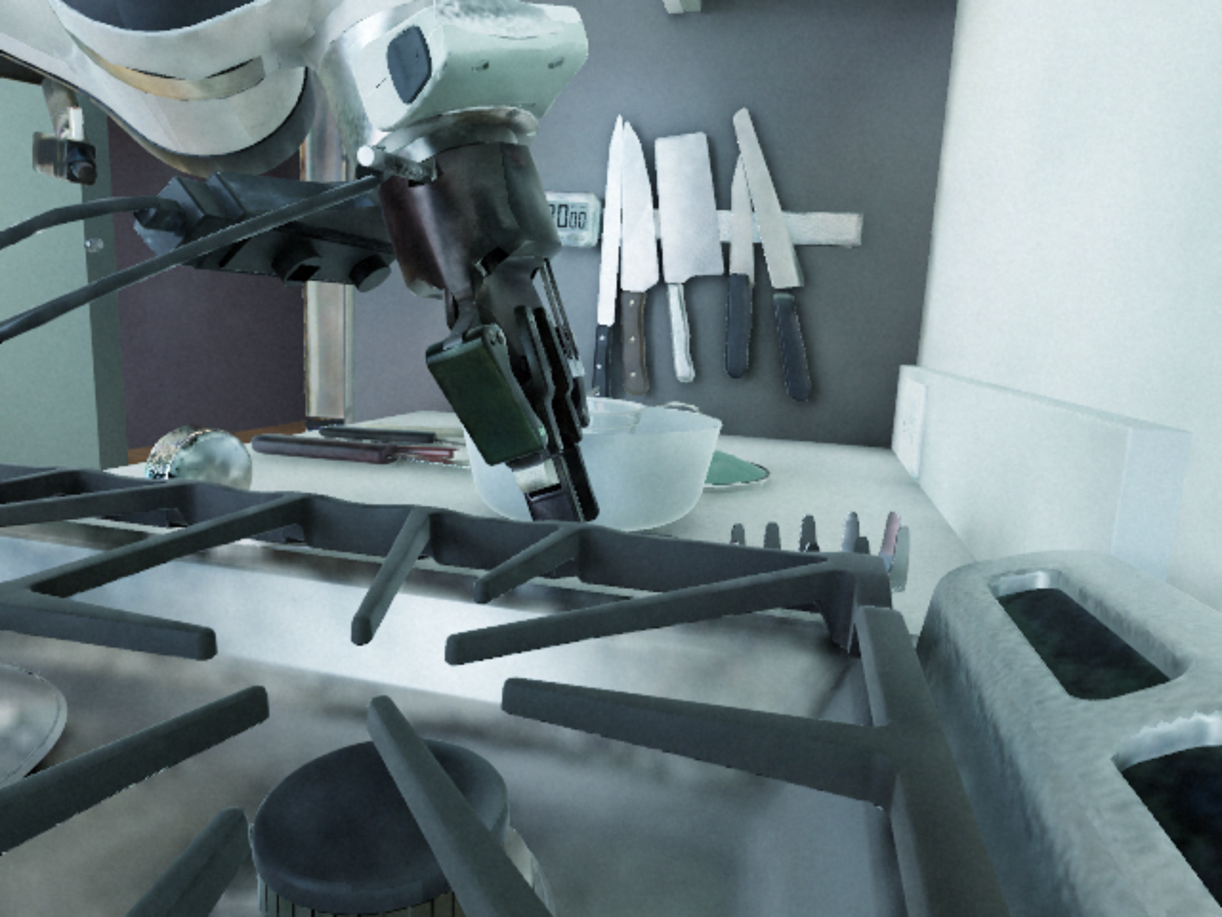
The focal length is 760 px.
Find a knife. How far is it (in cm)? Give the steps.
Pixel: (768, 201)
Endpoints: (733, 116), (789, 286)
Size in pixels = √((789 − 733)² + (286 − 116)²) = 179 px
Real size ≈ 20.9 cm
Distance = focal length × real size ÷ size in pixels = 760 × 20.9 ÷ 179 = 88.7 cm
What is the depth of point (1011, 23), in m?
0.578
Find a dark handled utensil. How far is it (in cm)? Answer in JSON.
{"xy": [296, 447], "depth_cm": 66.4}
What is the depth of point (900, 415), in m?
0.859
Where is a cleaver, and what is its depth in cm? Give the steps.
Pixel: (688, 193)
Endpoints: (662, 260), (721, 253)
Size in pixels = √((721 − 662)² + (260 − 253)²) = 59 px
Real size ≈ 7.2 cm
Distance = focal length × real size ÷ size in pixels = 760 × 7.2 ÷ 59 = 92.7 cm
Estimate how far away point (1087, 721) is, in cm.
14.3
